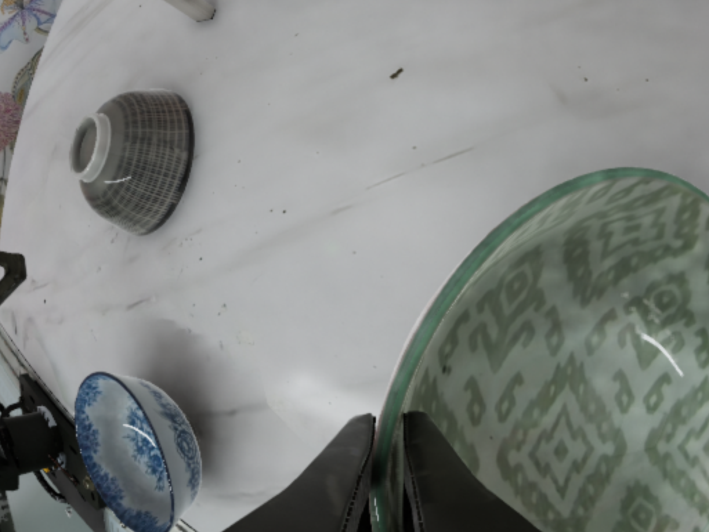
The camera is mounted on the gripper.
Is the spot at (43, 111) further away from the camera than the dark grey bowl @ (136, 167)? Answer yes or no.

yes

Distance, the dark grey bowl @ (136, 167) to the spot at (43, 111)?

roughly 33.3 cm

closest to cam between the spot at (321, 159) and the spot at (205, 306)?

the spot at (321, 159)

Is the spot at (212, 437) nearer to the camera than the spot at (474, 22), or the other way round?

the spot at (474, 22)

